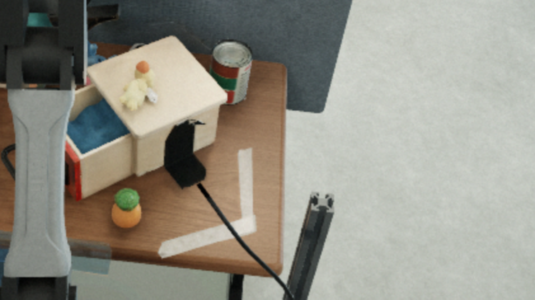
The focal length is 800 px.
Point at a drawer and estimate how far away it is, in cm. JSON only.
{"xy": [118, 164], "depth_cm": 108.4}
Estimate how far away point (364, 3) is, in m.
2.531
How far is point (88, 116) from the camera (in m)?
1.126
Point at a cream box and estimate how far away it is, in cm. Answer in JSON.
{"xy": [154, 130], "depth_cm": 105.3}
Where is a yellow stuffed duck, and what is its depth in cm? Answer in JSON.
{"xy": [135, 92], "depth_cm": 106.6}
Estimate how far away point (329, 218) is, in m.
0.651
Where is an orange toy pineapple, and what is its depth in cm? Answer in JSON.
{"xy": [125, 212], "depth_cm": 104.4}
